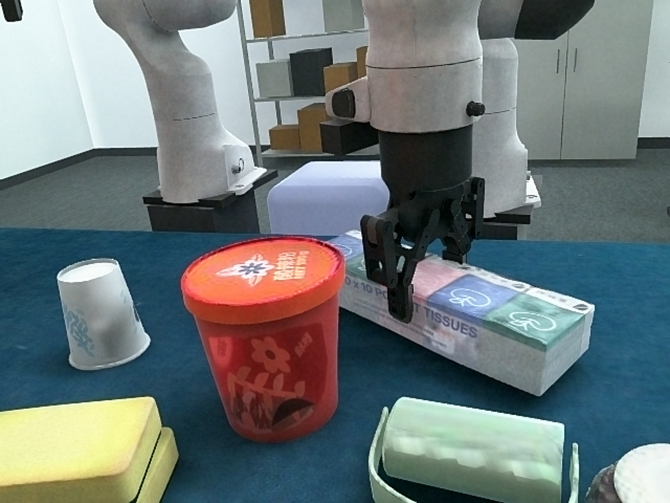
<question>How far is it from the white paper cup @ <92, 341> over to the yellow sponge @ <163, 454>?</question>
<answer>186 millimetres.</answer>
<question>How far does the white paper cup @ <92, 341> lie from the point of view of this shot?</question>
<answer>515 millimetres.</answer>
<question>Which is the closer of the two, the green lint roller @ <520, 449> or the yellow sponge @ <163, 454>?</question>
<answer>The green lint roller.</answer>
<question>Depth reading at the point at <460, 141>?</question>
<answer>431 millimetres.</answer>
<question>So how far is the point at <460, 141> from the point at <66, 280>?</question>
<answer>365 millimetres.</answer>
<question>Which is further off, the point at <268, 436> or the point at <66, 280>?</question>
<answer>The point at <66, 280>.</answer>
